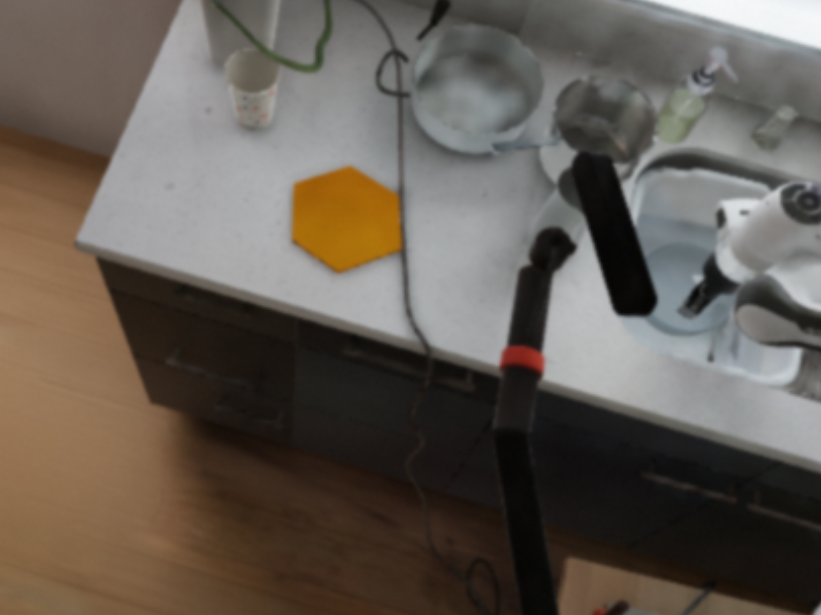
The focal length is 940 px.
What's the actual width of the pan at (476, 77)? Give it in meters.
0.22m.
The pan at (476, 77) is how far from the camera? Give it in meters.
1.63m.
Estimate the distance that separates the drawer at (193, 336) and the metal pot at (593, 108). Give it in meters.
0.82m.
